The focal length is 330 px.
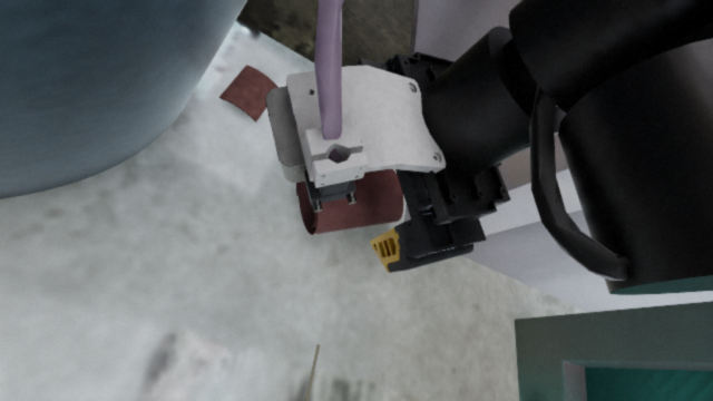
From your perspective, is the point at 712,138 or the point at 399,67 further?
the point at 399,67

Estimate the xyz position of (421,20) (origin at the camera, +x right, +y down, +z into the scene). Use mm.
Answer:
(95, -263, 480)

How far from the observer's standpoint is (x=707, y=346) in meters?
0.223

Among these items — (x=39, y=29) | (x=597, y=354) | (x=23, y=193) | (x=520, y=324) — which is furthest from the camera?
(x=520, y=324)

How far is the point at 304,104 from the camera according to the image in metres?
0.147

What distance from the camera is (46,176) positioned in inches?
6.30

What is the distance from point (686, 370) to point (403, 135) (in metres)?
0.297

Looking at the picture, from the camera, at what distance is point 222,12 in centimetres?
12.4

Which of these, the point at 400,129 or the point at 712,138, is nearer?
the point at 712,138

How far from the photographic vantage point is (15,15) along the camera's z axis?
6.9cm

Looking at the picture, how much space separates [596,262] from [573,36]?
0.077 m

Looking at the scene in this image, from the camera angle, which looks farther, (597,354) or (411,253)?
(597,354)

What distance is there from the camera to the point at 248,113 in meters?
0.259

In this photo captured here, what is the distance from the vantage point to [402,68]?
0.588 ft

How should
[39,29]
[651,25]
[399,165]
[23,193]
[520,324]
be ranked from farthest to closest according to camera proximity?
[520,324], [23,193], [399,165], [651,25], [39,29]

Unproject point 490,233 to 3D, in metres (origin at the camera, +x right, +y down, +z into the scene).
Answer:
(0.116, 0.028, 0.283)

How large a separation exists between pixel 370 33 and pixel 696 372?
0.473m

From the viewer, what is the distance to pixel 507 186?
22.4cm

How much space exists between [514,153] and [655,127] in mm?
75

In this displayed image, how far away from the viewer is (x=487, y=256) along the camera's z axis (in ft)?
1.094

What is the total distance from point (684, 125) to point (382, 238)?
6.17 inches

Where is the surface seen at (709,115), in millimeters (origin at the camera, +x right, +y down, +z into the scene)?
(85, -21, 79)

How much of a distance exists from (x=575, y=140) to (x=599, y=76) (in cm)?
2.8
